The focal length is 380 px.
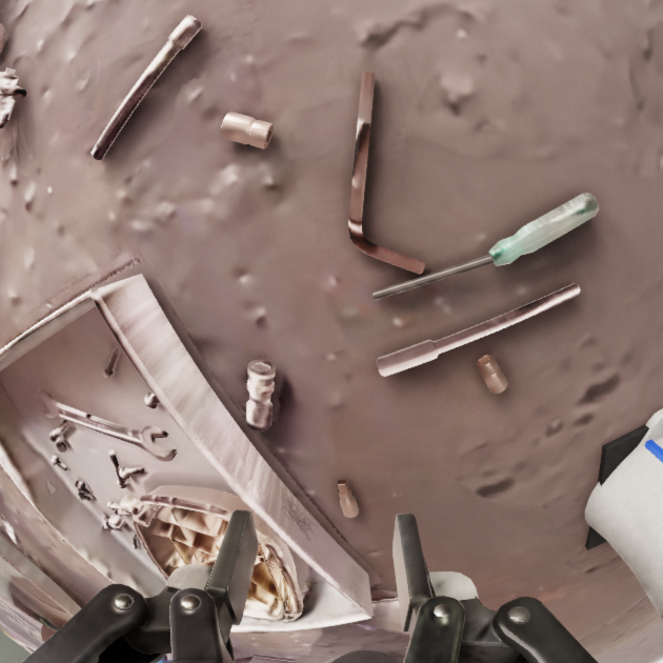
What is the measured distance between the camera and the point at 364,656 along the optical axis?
372 millimetres

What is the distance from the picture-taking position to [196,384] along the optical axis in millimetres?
233

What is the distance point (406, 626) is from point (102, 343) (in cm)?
25.1

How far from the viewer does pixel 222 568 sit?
9.5 centimetres

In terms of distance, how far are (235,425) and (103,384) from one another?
4.28 inches

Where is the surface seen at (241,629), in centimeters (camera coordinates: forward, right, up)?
(32.3, -9.6, -32.6)

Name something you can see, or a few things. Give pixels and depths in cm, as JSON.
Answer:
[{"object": "allen key", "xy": [361, 125], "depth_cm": 17.4}, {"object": "green screwdriver", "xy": [589, 207], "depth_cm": 17.2}, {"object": "larger silver socket", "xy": [263, 414], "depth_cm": 23.7}]

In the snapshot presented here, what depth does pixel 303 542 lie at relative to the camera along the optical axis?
0.846ft

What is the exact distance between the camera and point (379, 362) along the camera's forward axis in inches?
8.79

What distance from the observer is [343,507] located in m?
0.275

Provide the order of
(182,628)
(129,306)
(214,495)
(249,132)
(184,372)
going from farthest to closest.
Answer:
(214,495) → (184,372) → (129,306) → (249,132) → (182,628)

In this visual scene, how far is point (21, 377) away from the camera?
27.1 cm

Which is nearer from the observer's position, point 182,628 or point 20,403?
point 182,628

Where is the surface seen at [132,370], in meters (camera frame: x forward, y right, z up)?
(0.250, -0.141, -0.033)

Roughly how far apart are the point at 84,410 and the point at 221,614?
0.843 feet

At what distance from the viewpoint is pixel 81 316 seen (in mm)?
235

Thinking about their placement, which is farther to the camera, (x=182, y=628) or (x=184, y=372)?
(x=184, y=372)

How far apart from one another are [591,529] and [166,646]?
400mm
